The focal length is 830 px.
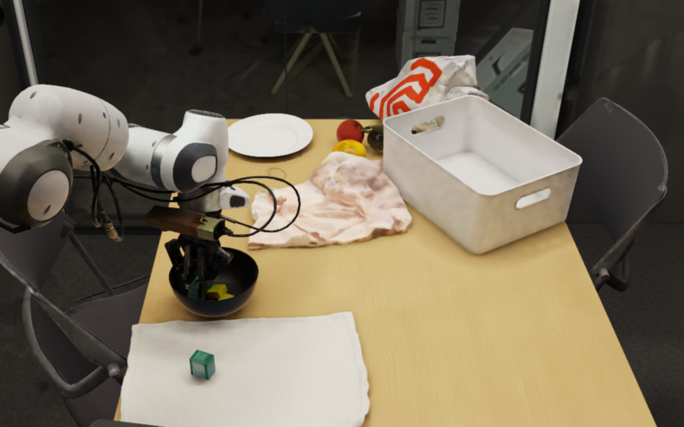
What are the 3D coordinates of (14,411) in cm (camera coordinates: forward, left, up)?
(271.2, 106.5, -64.4)

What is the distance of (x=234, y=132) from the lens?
2.20m

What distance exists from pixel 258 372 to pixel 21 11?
203.6cm

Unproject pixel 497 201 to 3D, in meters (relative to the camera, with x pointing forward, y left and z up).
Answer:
(1.711, -0.318, 0.025)

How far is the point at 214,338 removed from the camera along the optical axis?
1552 millimetres

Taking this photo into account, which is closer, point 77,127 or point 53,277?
point 77,127

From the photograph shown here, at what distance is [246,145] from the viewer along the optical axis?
2162 millimetres

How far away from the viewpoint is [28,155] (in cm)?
103.4

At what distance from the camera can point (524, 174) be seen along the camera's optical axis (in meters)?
2.00

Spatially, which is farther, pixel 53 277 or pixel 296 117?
pixel 53 277

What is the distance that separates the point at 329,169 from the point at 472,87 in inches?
18.08

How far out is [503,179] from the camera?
6.692ft

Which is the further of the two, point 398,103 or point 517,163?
point 398,103

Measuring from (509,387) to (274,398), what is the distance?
413 millimetres

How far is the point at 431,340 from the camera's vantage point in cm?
156.3

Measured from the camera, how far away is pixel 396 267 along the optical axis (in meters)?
1.75

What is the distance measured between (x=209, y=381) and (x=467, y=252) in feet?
2.09
